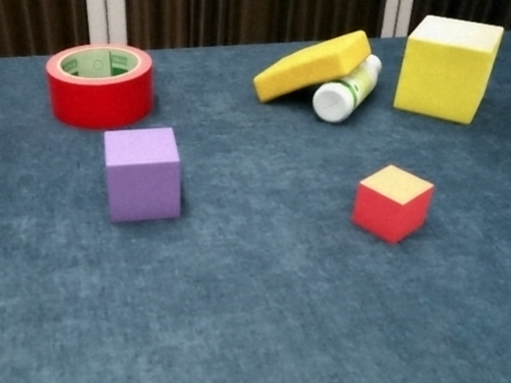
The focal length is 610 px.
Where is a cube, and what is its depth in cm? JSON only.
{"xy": [394, 192], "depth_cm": 42.1}
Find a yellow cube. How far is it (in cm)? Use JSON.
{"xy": [430, 81], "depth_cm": 57.1}
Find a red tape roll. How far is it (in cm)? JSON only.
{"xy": [97, 102], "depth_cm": 55.4}
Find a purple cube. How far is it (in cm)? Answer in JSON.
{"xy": [150, 190], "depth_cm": 43.8}
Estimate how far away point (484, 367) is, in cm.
34.2
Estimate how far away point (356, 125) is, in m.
0.57
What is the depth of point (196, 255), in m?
0.42
